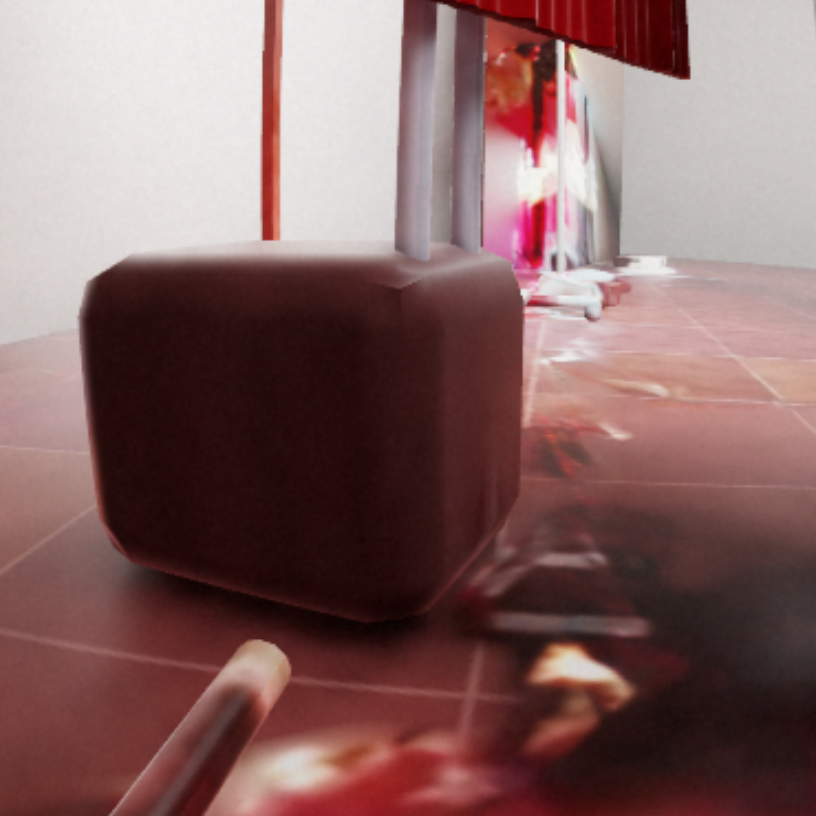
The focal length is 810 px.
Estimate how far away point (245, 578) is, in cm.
53.4
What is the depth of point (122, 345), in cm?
51.7
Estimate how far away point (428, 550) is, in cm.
50.6
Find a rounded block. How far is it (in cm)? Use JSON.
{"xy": [199, 398], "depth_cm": 50.3}
